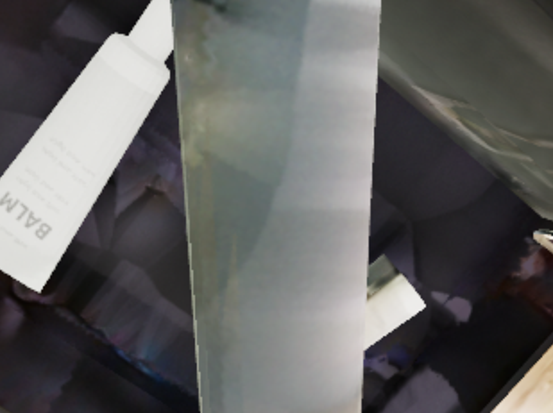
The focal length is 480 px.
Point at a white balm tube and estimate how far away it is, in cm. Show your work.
Location: (95, 131)
Endpoints: (35, 134), (107, 181)
Apparent size = √((107 − 35)² + (181 − 134)²) = 86 px
Actual size ≈ 3.4 cm
Distance from the camera = focal length × actual size ÷ apparent size = 480 × 3.4 ÷ 86 = 19.0 cm
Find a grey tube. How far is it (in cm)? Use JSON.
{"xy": [276, 329], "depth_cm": 7.3}
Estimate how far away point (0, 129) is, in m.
0.207
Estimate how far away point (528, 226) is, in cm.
23.6
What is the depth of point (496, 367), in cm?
20.2
